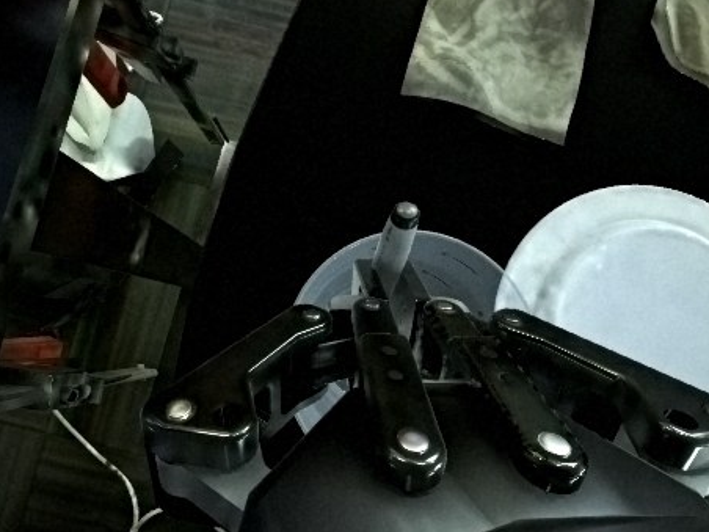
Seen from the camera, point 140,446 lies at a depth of 35 inches.
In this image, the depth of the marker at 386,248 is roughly 6 inches.
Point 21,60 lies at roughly 7 inches from the camera.
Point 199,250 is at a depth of 29 inches.
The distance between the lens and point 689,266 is 11 inches.
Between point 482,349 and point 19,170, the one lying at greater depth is point 19,170.
